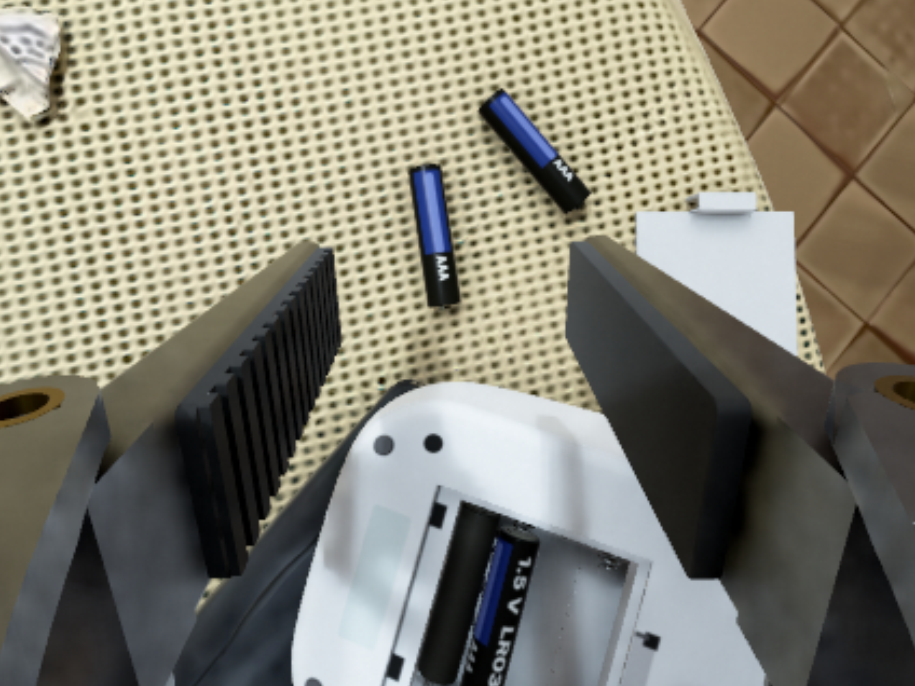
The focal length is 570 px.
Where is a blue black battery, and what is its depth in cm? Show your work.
Pixel: (424, 180)
Endpoints: (423, 164), (445, 308)
Span in pixels = √((445 - 423)² + (308 - 164)²) = 146 px
Physical span ≈ 4.4 cm
Depth = focal length × physical span / span in pixels = 570 × 4.4 / 146 = 17.2 cm
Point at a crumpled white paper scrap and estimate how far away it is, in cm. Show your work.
Pixel: (31, 44)
Endpoints: (6, 99), (23, 6)
Span in pixels = √((23 - 6)² + (99 - 6)²) = 95 px
Physical span ≈ 2.8 cm
Depth = focal length × physical span / span in pixels = 570 × 2.8 / 95 = 16.8 cm
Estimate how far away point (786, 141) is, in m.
1.06
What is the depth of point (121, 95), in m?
0.17
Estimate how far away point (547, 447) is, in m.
0.14
